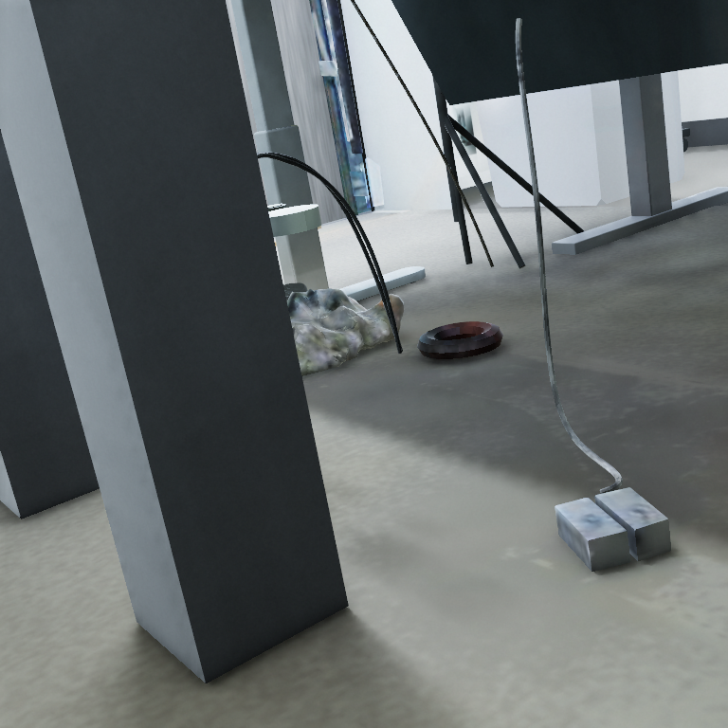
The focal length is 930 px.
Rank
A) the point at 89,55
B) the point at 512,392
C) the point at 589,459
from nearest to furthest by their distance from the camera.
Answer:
1. the point at 89,55
2. the point at 589,459
3. the point at 512,392

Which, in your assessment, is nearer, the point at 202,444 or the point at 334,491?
the point at 202,444

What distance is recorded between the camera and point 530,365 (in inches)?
53.76

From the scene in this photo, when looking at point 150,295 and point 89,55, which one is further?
point 150,295

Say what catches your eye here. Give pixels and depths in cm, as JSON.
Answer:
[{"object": "rectangular block", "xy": [600, 548], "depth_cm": 78.7}, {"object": "ring", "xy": [464, 342], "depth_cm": 143.9}]

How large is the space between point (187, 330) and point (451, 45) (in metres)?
1.417

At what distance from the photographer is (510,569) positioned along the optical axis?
2.692 feet

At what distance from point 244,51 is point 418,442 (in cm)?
98.8

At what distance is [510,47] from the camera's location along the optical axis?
179.1 cm

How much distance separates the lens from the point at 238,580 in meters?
0.737

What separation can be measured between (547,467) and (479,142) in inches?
49.42

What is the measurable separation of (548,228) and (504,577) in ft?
5.784

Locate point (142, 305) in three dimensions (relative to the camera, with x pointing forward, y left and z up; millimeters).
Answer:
(661, 157, 41)

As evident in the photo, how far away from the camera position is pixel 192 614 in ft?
2.350

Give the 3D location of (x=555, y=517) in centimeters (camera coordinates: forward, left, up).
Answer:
(89.9, -18.5, -14.8)

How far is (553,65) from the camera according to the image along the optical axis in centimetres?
172.0

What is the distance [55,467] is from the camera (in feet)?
3.768

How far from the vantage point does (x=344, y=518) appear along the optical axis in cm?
98.0
